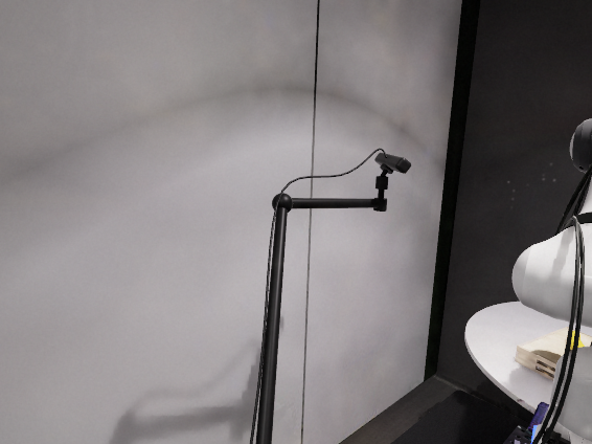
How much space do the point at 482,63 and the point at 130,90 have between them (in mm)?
1769

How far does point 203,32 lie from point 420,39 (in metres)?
1.087

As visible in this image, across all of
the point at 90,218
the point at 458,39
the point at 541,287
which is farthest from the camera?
the point at 458,39

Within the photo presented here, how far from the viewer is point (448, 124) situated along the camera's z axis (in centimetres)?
202.1

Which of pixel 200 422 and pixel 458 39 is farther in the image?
pixel 458 39

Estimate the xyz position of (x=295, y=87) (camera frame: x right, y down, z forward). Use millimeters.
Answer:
(-1, -445, 1310)

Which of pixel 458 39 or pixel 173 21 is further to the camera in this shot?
pixel 458 39

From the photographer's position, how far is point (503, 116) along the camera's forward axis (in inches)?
76.74

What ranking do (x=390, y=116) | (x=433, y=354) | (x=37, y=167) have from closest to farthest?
(x=37, y=167), (x=390, y=116), (x=433, y=354)

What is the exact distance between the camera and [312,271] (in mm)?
1520

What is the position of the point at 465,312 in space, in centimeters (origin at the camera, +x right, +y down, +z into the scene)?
(95.6, 50.8, 221.6)

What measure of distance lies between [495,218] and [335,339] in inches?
42.00

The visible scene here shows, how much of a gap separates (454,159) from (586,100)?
629 millimetres

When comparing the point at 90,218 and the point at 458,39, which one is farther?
the point at 458,39

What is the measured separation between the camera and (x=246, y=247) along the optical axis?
4.227ft

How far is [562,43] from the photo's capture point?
1.730 meters

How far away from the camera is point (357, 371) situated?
184.4cm

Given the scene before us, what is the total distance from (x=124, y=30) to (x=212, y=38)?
23.6cm

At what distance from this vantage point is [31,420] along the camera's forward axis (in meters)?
0.953

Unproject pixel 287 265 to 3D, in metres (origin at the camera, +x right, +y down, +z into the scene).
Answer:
(-0.031, 0.155, 1.425)

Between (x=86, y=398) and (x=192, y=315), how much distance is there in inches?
12.97

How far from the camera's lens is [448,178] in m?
2.128

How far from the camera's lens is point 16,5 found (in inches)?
31.46
